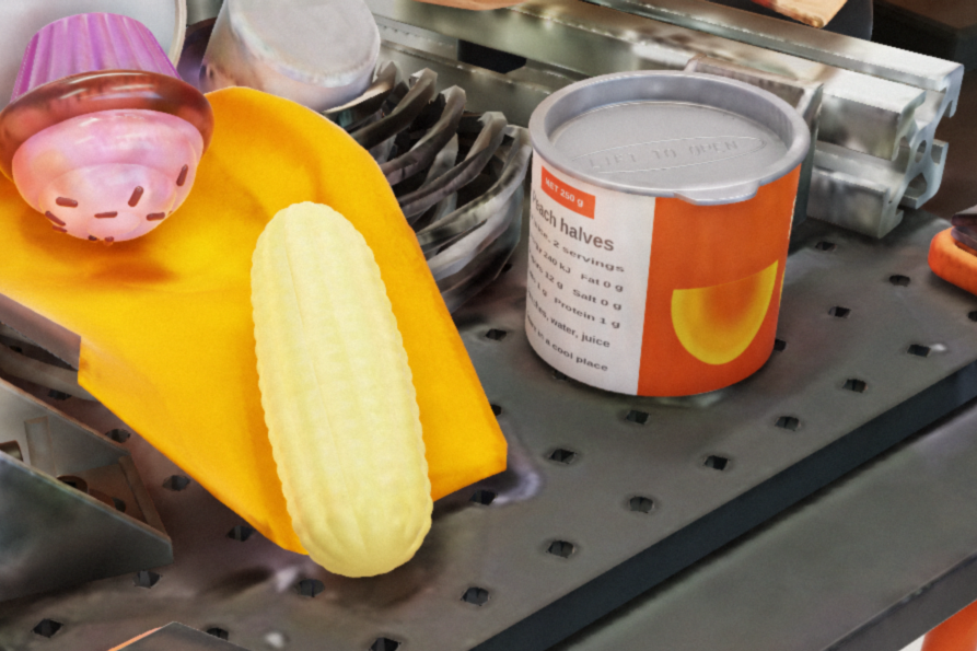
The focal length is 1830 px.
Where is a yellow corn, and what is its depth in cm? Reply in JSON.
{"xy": [322, 324], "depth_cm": 39.1}
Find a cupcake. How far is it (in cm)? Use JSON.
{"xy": [68, 155], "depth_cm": 40.7}
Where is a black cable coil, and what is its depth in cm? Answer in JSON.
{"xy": [449, 165], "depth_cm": 49.5}
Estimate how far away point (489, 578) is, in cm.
39.6
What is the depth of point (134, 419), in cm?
37.6
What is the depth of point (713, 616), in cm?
40.4
